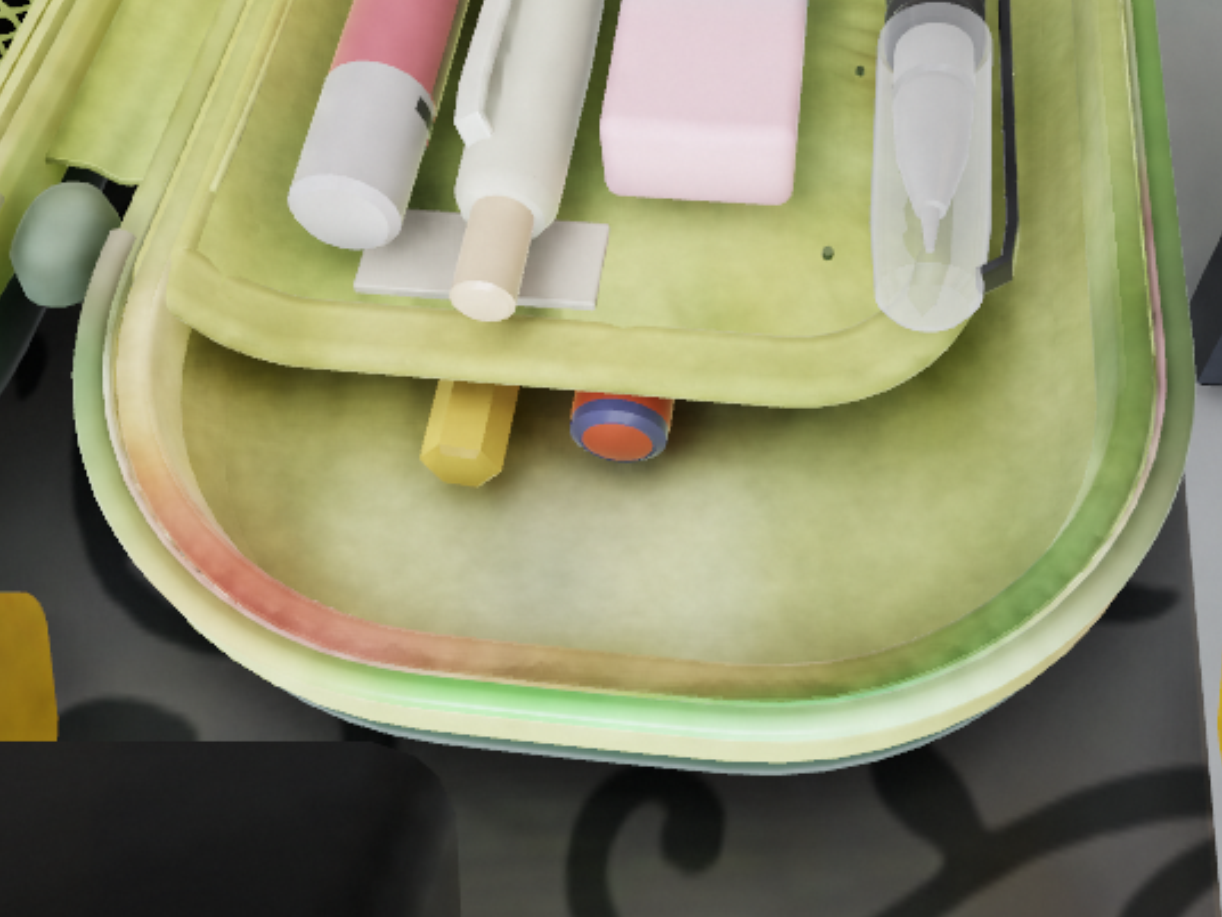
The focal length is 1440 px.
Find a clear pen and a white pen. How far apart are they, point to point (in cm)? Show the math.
Clear pen: pixel (951, 192), depth ≈ 13.6 cm
White pen: pixel (543, 69), depth ≈ 14.6 cm
Offset in the image plane ≈ 4.2 cm
Depth offset = 14.6 - 13.6 = 1.0 cm
Distance = √(offset in the image plane² + depth offset²) = √(4.2² + 1.0²) = 4.3 cm
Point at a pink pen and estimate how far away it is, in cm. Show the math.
Pixel: (361, 185)
Edge pixels: (335, 56), (442, 91)
Size in pixels = √((442 - 335)² + (91 - 56)²) = 113 px
Real size ≈ 1.1 cm
Depth = focal length · real size / size in pixels = 1440 · 1.1 / 113 = 14.0 cm
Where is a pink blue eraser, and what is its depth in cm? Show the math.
Pixel: (689, 142)
Edge pixels: (613, 49), (802, 63)
Size in pixels = √((802 - 613)² + (63 - 49)²) = 190 px
Real size ≈ 1.9 cm
Depth = focal length · real size / size in pixels = 1440 · 1.9 / 190 = 14.4 cm
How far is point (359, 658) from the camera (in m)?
0.114
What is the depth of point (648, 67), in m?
0.145
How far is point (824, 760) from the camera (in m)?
0.118
